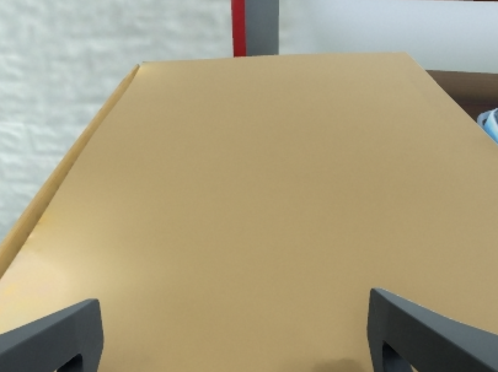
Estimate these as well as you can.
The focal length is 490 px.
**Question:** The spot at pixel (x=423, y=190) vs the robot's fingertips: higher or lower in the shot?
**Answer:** Higher

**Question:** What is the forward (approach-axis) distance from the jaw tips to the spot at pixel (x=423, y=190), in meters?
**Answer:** Around 0.082 m

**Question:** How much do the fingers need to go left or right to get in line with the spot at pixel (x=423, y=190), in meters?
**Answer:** Right: 0.075 m

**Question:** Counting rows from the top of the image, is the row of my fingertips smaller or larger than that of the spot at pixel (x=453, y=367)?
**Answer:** Smaller

